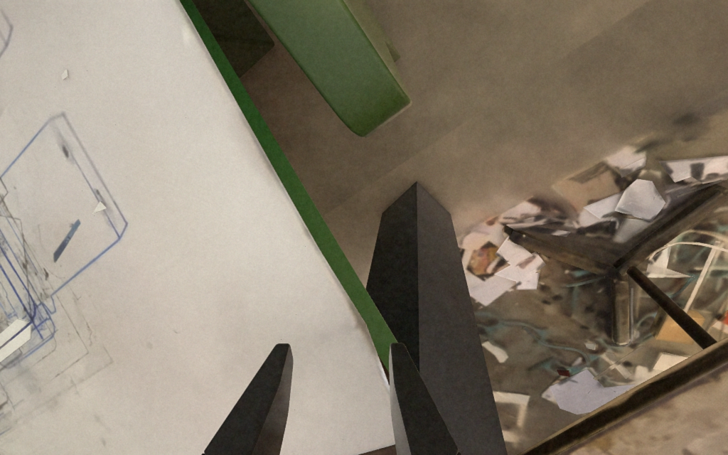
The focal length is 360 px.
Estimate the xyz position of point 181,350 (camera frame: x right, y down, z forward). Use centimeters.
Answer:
(-12.8, 8.7, 25.3)

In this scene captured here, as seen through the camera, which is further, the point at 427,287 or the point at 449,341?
the point at 427,287

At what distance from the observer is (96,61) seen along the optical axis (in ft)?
0.762

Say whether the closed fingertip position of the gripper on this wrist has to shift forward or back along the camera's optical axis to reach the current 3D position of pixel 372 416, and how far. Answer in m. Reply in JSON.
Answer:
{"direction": "forward", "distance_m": 0.100}

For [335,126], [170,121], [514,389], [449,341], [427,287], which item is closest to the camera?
[170,121]

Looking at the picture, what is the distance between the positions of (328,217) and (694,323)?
894 millimetres

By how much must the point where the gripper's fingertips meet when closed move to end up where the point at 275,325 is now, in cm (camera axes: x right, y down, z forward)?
(-4.8, 2.2, 11.1)

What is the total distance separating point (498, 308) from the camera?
1150 millimetres

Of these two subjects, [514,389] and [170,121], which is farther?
[514,389]

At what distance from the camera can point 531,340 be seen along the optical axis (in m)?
1.183

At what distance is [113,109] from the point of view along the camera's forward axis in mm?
235

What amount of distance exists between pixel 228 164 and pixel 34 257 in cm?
20.4

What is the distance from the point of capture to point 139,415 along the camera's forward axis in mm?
279

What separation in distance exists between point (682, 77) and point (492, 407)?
88.7 centimetres

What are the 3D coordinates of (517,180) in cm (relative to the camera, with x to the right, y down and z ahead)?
(41.6, -12.6, 97.2)

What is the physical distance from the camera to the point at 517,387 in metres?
1.274

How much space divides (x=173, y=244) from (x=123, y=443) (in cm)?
18.5

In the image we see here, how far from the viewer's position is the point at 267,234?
0.214 metres

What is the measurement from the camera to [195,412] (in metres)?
0.259

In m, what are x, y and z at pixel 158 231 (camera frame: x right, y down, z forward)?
(-0.137, 0.003, 0.240)

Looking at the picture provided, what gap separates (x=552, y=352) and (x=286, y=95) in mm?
1153

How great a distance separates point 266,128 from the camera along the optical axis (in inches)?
10.68

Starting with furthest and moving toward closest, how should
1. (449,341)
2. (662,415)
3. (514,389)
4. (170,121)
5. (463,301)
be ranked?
1. (514,389)
2. (463,301)
3. (449,341)
4. (662,415)
5. (170,121)

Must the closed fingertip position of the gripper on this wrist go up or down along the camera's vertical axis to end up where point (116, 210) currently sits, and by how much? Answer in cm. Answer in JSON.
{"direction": "up", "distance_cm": 5.1}

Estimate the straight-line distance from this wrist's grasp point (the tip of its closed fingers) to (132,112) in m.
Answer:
0.215

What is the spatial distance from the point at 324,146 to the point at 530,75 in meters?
0.546

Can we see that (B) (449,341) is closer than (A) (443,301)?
Yes
